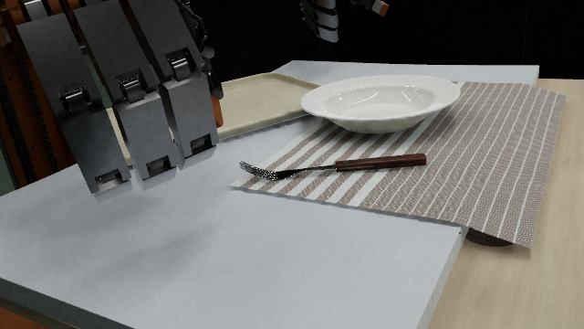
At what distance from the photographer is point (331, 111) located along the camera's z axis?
712 millimetres

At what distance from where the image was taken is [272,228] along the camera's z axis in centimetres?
45.9

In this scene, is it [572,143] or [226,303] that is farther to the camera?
[572,143]

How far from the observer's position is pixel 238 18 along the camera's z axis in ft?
7.546

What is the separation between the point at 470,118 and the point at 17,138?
862 millimetres

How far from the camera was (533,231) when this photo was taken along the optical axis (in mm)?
430

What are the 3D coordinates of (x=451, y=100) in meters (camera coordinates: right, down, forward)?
(0.197, -0.078, 0.620)

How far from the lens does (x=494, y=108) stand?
69.4 centimetres

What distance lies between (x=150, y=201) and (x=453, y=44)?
64.30 inches

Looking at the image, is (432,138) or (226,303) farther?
(432,138)

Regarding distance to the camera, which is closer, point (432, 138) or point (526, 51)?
point (432, 138)

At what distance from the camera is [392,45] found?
6.618ft

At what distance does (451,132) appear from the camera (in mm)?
632

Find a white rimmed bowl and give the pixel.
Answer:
(414,102)

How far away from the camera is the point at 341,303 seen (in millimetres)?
353

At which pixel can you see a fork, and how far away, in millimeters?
[372,163], 543 millimeters

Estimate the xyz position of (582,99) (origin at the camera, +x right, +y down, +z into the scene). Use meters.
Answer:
(0.444, -0.100, 0.767)

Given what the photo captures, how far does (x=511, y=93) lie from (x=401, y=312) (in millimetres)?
520

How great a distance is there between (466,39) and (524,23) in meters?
0.201
